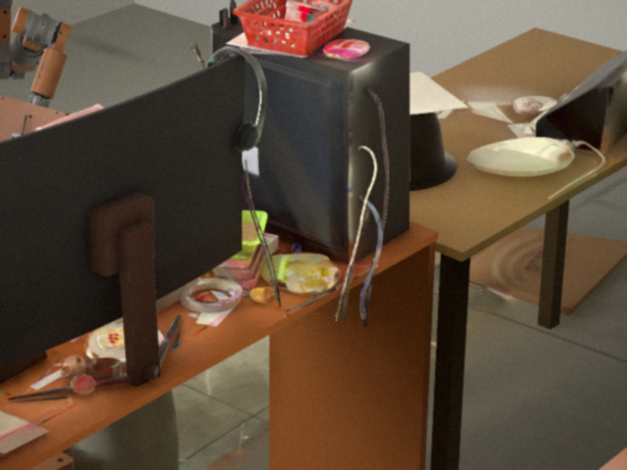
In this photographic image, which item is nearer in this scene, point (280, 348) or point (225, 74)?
point (225, 74)

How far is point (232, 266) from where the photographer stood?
299.4 centimetres

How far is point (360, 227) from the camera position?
2.998 meters

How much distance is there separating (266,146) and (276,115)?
2.70 inches

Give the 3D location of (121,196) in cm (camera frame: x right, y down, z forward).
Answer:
(-28.5, -5.8, 265.4)

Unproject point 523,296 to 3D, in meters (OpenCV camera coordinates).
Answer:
(0.543, 0.158, 4.618)

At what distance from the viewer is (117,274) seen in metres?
2.700

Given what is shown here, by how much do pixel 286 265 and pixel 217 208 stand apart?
231 mm

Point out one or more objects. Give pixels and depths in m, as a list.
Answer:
- white sheet [435, 94]: 3.542 m
- red basket [303, 42]: 2.975 m
- black curved monitor [163, 227]: 2.756 m
- dark headset [252, 137]: 2.842 m
- small brown figurine [77, 364]: 2.703 m
- tape roll [195, 303]: 2.922 m

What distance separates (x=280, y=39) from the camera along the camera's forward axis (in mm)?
2994

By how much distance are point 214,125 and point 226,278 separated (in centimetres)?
32.5

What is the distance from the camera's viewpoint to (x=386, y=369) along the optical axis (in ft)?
11.102

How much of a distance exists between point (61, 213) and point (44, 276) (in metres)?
0.096

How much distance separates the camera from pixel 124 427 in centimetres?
353.1

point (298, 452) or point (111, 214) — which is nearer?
point (111, 214)

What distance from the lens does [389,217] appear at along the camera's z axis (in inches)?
123.79

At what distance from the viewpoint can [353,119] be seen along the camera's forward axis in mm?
2971
